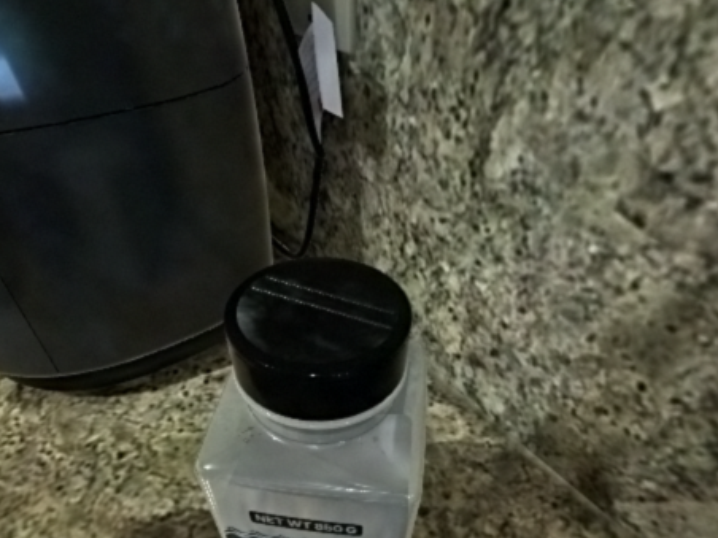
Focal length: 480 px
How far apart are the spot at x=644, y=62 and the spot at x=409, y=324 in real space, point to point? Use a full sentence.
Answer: The segment joining the spot at x=644, y=62 and the spot at x=409, y=324 has a length of 13.5 cm.
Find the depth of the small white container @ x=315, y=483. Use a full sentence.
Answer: Seen from the camera, the small white container @ x=315, y=483 lies at a depth of 13.1 cm.
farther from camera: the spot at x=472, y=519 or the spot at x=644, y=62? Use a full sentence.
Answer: Checking the spot at x=472, y=519 against the spot at x=644, y=62, the farther from the camera turns out to be the spot at x=472, y=519.
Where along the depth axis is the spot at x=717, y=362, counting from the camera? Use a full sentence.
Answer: The camera is separated from the spot at x=717, y=362 by 19.4 cm.
